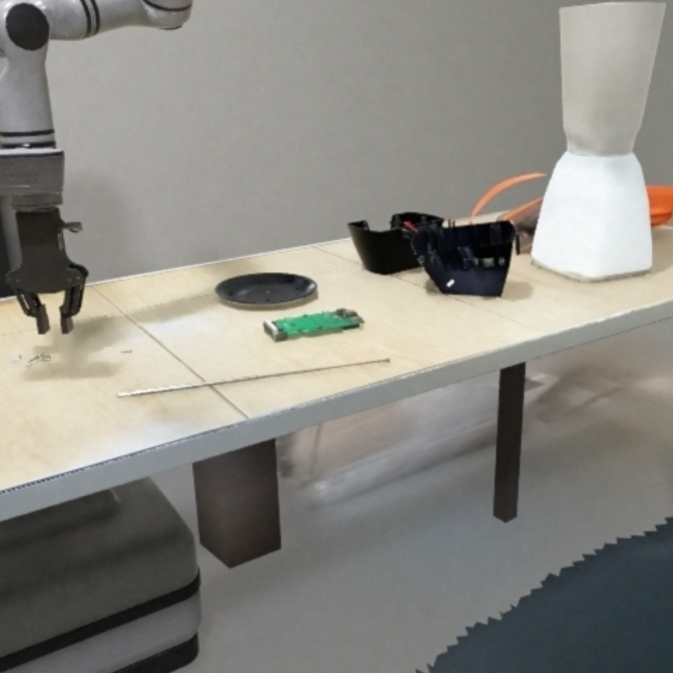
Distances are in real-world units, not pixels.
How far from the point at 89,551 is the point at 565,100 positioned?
1.02m

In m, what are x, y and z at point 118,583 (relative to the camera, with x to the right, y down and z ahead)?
(-0.352, 0.400, 1.244)

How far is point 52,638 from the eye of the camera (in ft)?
3.96

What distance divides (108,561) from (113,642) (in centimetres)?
14.6

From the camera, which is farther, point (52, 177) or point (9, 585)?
point (9, 585)

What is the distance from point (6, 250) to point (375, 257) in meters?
0.58

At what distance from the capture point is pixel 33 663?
3.946 ft

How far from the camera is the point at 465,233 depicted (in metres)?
1.11

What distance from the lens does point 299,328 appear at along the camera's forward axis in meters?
0.95

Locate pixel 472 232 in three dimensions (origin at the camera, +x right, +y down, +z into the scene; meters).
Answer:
(0.198, -0.152, 1.109)

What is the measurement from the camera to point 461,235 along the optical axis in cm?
111.6

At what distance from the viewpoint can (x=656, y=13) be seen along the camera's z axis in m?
1.02

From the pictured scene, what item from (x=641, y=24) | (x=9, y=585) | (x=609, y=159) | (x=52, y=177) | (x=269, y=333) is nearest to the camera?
(x=52, y=177)

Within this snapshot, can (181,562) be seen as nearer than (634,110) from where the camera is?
No

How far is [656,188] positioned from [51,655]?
127.9 centimetres

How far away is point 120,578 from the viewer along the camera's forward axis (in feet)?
4.08

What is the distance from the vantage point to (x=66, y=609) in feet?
3.96
